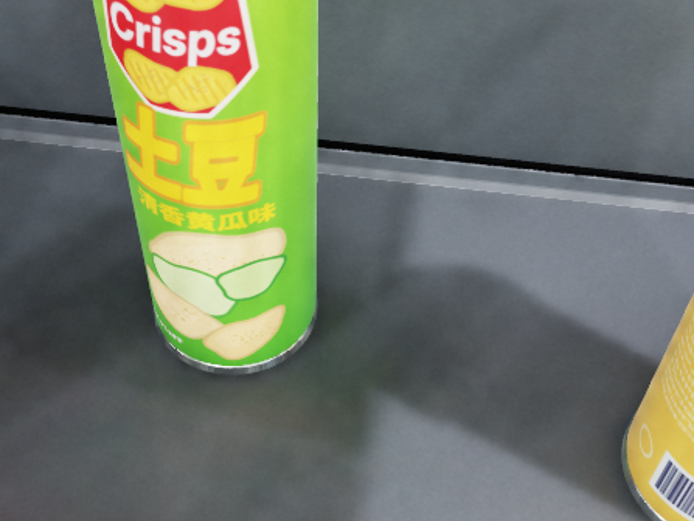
Of the spot at [8, 417] and the green chip can near [249, 146], the one sitting further away is the spot at [8, 417].
Of the two, the spot at [551, 273] and the spot at [250, 127], the one nearest the camera is the spot at [250, 127].
distance from the green chip can near [249, 146] to the spot at [8, 417] is roughly six inches
The spot at [433, 341] appears at a camera distance of seventeen inches.
Between the spot at [242, 354] and the spot at [494, 227], the one lying at greater depth is the spot at [494, 227].
In the real scene, the spot at [433, 341] and the spot at [242, 354] are separated by three inches, point to point.
In camera coordinates, the spot at [499, 413] has a depth of sixteen inches.
